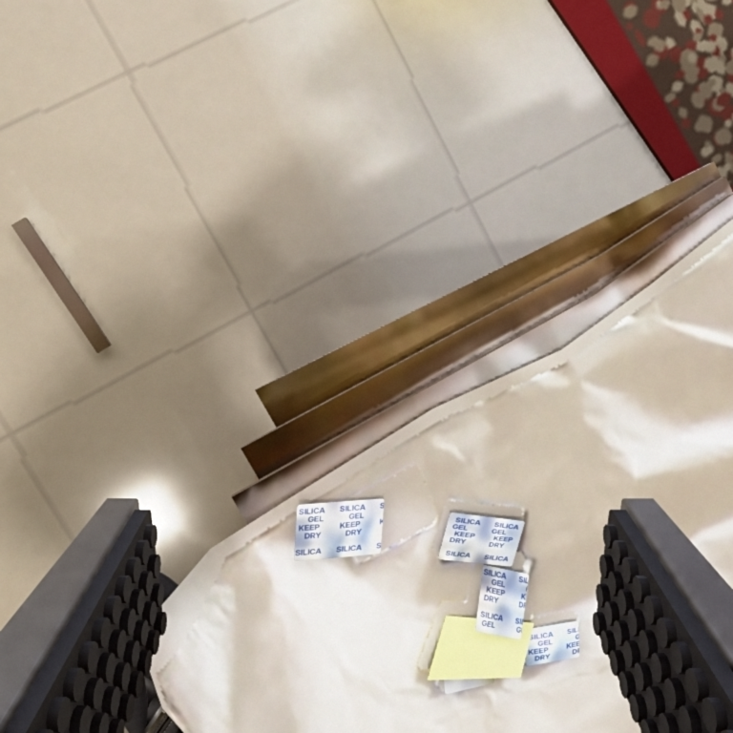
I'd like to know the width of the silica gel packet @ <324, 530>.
28 mm
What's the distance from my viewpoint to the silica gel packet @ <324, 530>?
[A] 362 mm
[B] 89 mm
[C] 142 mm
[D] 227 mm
[A]
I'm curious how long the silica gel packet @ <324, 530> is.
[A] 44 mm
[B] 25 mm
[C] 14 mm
[A]
